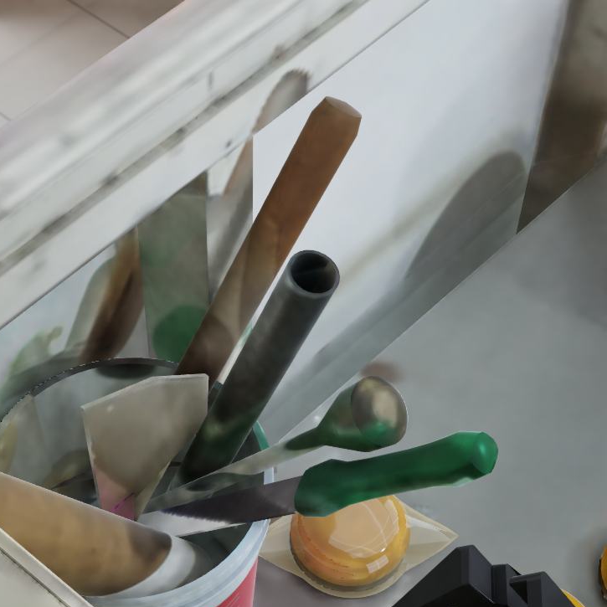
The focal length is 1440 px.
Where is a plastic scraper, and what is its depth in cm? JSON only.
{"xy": [129, 434], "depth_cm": 85.9}
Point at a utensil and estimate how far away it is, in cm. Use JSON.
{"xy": [353, 414], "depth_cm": 78.0}
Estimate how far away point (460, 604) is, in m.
0.590
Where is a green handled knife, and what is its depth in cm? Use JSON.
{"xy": [261, 503], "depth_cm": 86.7}
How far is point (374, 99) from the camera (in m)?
1.083
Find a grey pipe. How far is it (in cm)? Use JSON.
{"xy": [291, 326], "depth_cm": 77.3}
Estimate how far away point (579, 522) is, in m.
1.063
